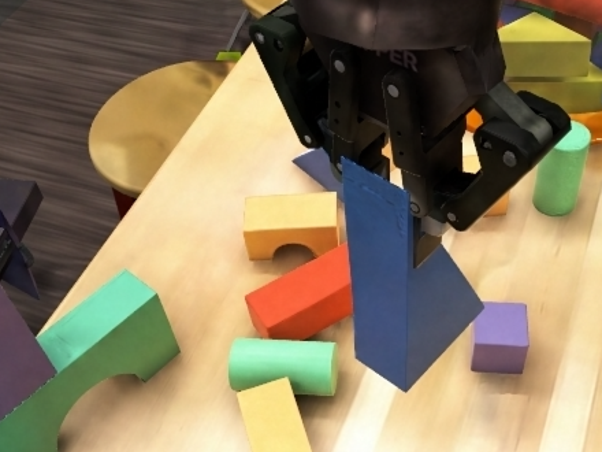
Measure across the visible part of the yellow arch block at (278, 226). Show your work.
Physical size ≈ 7.7 cm
Edges: (243, 229), (339, 223)
Size in pixels = sqrt((339 - 243)^2 + (229 - 223)^2) = 96 px
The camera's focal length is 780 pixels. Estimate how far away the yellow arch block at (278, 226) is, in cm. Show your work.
Depth = focal length * physical size / size in pixels = 780 * 7.7 / 96 = 62.6 cm
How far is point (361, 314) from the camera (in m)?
0.401
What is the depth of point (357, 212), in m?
0.343
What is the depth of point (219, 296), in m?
0.629
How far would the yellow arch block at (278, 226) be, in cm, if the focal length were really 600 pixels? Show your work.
Depth = focal length * physical size / size in pixels = 600 * 7.7 / 96 = 48.1 cm
